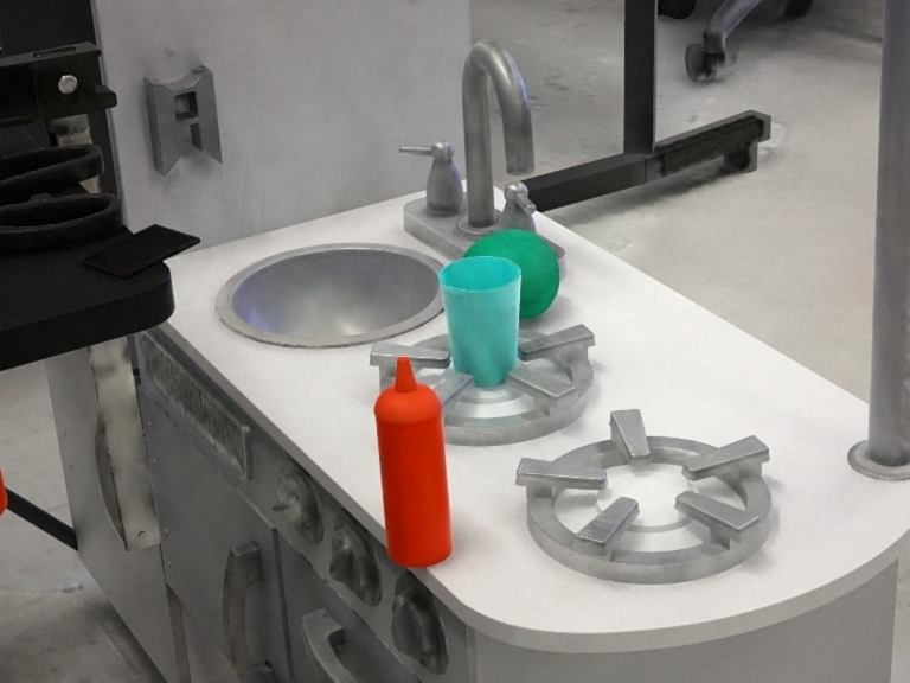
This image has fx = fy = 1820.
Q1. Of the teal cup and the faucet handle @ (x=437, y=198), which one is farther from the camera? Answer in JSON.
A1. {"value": "faucet handle"}

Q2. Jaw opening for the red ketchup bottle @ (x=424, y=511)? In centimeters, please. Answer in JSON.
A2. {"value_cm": 3.4}

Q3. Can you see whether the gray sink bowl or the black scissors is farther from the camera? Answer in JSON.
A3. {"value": "gray sink bowl"}

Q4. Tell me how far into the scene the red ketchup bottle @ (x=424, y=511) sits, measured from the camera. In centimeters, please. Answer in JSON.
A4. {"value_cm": 93.7}

